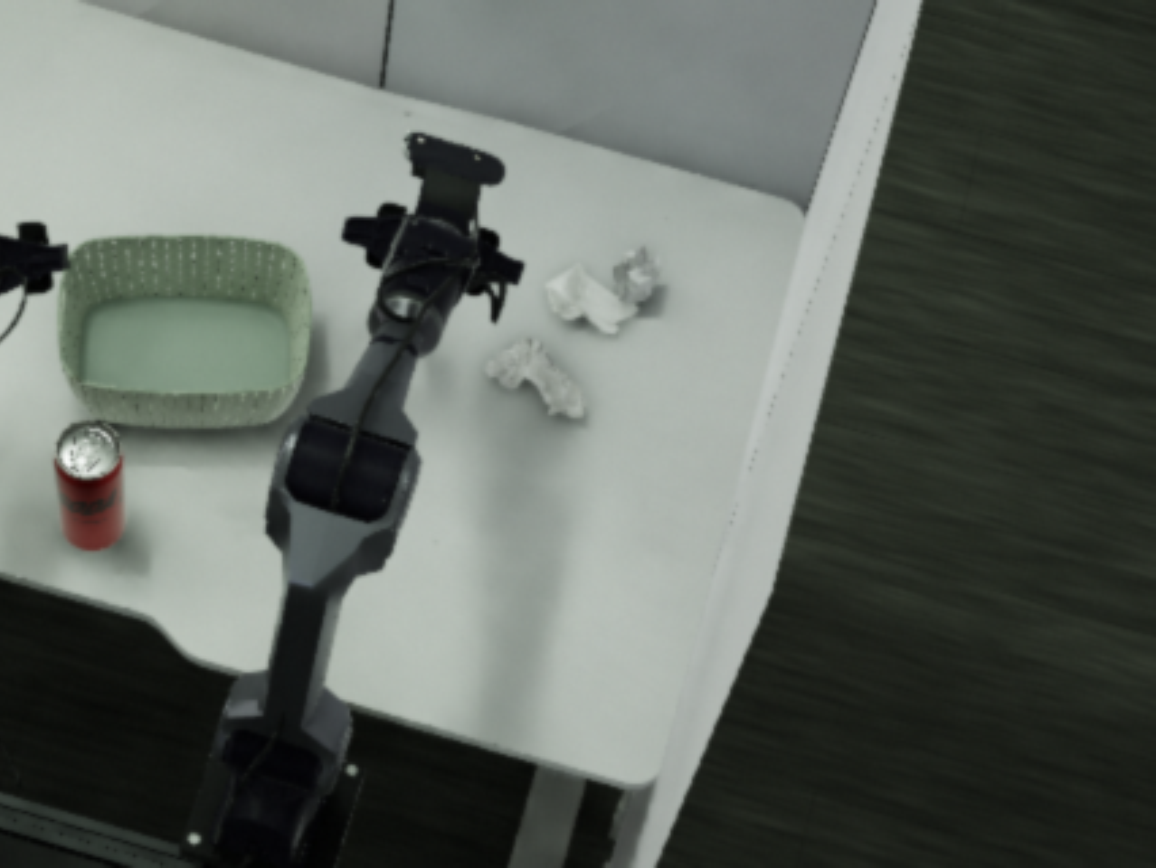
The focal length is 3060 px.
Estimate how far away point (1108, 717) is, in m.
3.417
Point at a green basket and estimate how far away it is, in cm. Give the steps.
Position in the image: (150, 375)
Edges: (57, 330), (312, 330)
Size in the image = 312 − 57 = 255 px
Real size ≈ 21.8 cm
Depth = focal length × real size / size in the image = 3060 × 21.8 / 255 = 261.6 cm
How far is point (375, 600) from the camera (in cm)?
259.9
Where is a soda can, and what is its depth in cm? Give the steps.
Position in the image: (93, 522)
Edges: (57, 487), (124, 483)
Size in the image = √((124 − 57)² + (487 − 483)²) = 67 px
Real size ≈ 5.4 cm
Depth = focal length × real size / size in the image = 3060 × 5.4 / 67 = 246.6 cm
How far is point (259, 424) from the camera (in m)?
2.664
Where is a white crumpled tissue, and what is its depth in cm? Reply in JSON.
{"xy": [636, 275], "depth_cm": 270.1}
